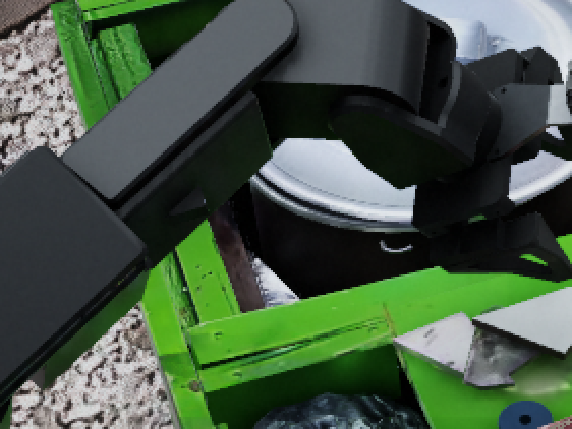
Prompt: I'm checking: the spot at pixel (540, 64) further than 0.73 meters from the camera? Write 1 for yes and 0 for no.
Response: 1

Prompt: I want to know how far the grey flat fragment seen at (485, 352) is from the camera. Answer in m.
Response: 1.47 meters

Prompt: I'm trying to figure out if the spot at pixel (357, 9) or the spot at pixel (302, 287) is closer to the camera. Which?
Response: The spot at pixel (357, 9)

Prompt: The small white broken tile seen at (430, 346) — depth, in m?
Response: 1.47 meters

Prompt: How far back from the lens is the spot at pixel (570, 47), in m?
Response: 1.64 meters

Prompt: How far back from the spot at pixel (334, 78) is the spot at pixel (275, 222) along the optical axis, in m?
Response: 0.36 meters

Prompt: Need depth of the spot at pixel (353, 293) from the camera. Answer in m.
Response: 1.52 meters

